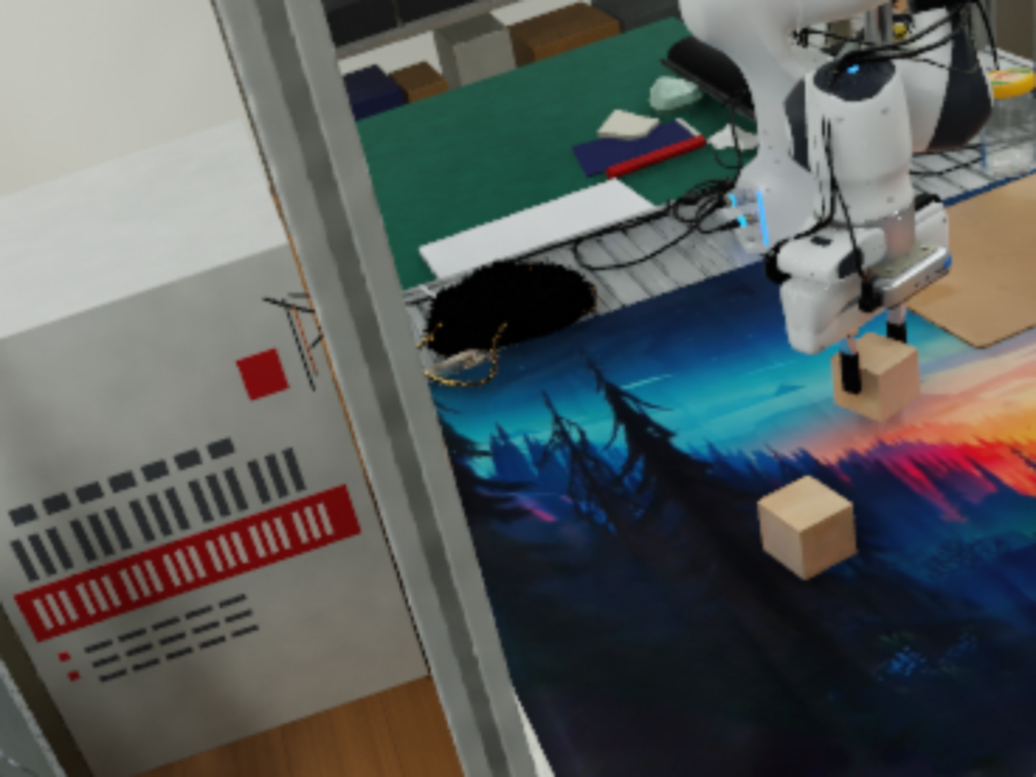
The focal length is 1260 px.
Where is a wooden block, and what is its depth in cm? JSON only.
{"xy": [899, 378], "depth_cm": 126.3}
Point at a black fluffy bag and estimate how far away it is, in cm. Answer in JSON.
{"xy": [558, 297], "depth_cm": 161.8}
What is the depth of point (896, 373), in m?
1.26
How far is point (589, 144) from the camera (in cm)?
223.5
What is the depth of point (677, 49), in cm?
235.1
